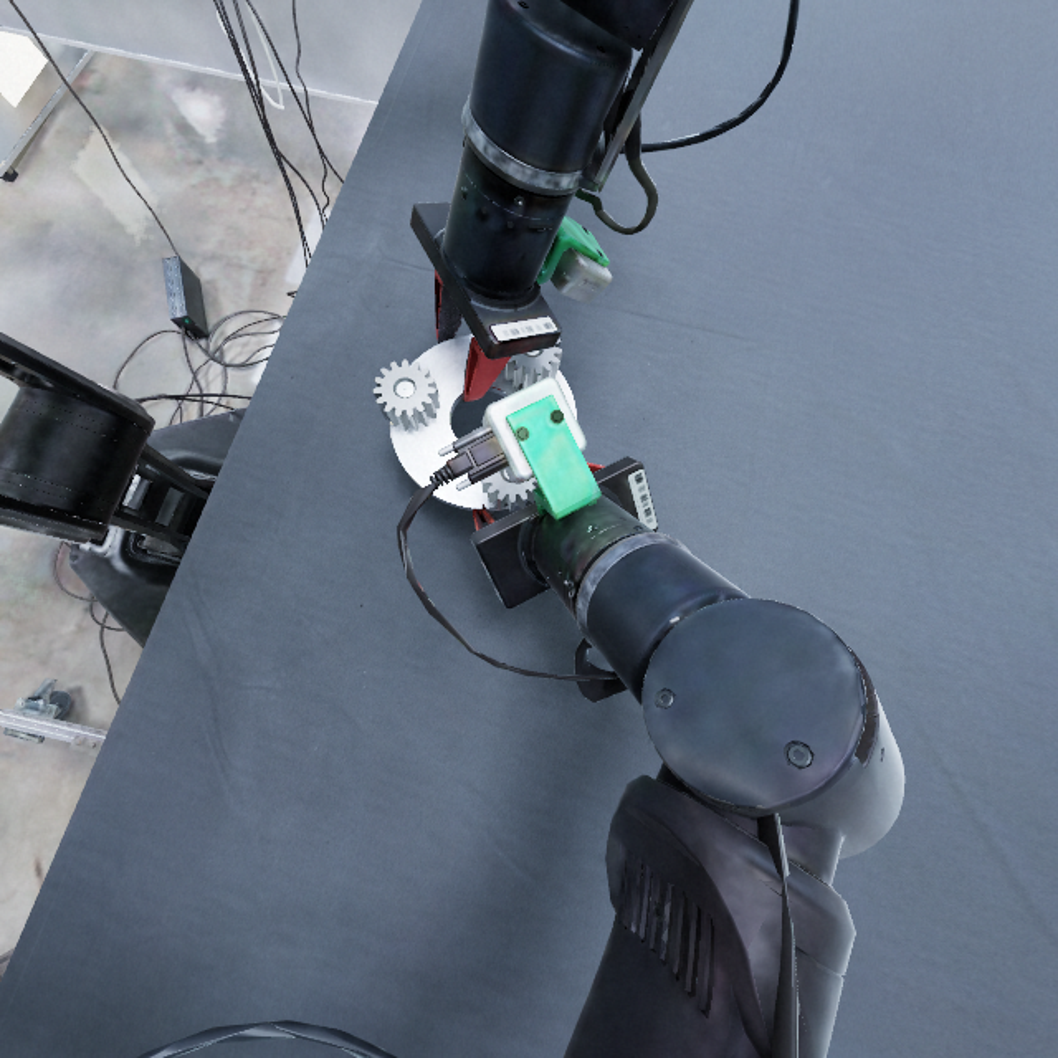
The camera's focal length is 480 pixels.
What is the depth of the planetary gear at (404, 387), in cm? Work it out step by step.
Physical size ≈ 4.3 cm
Edges: (393, 362), (419, 422)
Apparent size = sqrt((419 - 393)^2 + (422 - 362)^2) = 65 px
Depth = focal length * physical size / apparent size = 480 * 4.3 / 65 = 31.8 cm
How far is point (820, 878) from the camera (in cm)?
11.9
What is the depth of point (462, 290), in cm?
26.9
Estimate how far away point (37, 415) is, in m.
0.53
